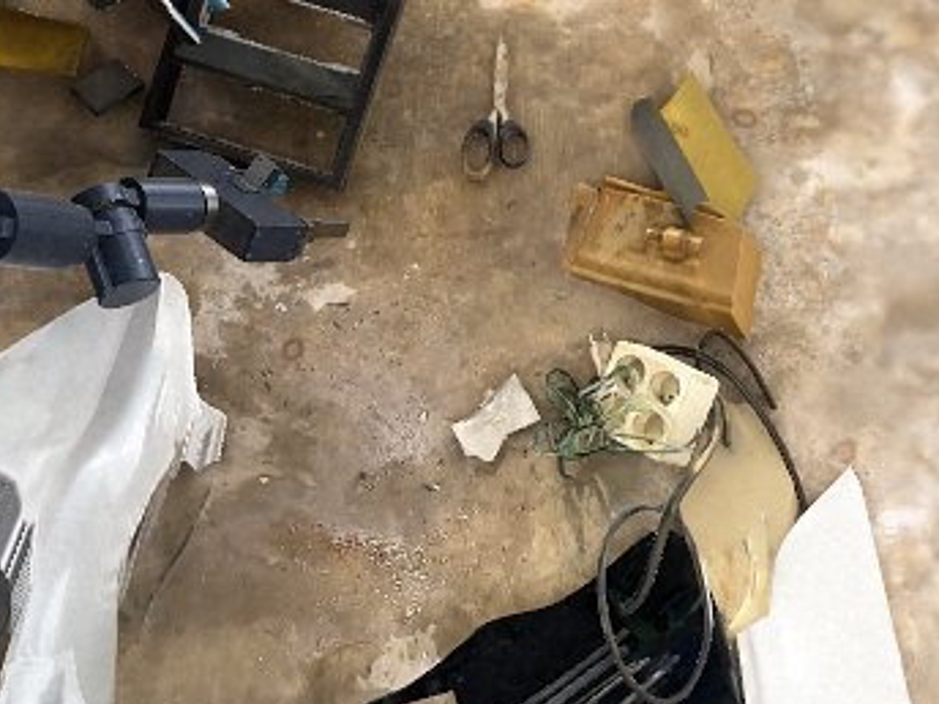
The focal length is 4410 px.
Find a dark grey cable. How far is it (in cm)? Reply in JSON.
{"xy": [672, 503], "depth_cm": 434.1}
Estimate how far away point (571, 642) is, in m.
4.364
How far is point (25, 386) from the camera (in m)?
4.355
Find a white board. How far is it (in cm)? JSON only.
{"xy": [806, 669], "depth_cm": 433.7}
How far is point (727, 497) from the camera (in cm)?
442.7
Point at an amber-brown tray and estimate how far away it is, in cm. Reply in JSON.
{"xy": [610, 238], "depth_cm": 456.6}
